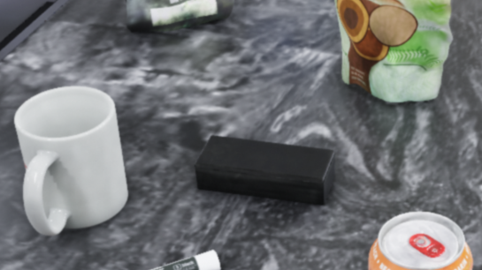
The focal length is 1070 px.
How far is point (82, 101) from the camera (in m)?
0.939
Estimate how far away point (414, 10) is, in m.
1.027
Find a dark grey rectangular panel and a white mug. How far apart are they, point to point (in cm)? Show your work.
Dark grey rectangular panel: pixel (4, 0), depth ≈ 126.3 cm
White mug: pixel (81, 148), depth ≈ 87.8 cm
Offset across the image ≈ 25.9 cm
Depth offset = 126.3 − 87.8 = 38.5 cm
Total distance = √(offset across the image² + depth offset²) = √(25.9² + 38.5²) = 46.4 cm
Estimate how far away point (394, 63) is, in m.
1.062
